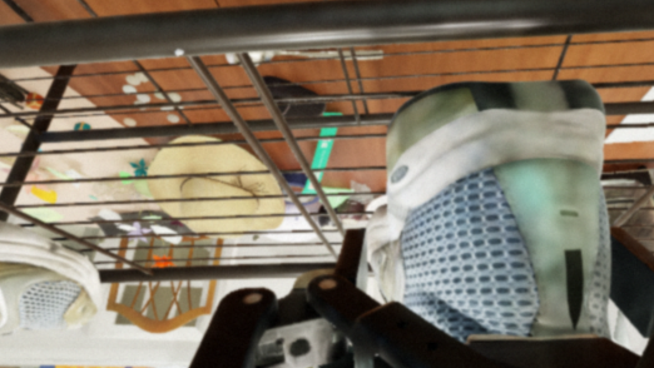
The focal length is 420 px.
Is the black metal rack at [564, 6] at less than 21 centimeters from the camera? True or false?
True.
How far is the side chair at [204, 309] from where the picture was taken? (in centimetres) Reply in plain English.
The distance between the lens and the side chair at [204, 309] is 195.6 centimeters.
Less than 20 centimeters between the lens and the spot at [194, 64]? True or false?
True.
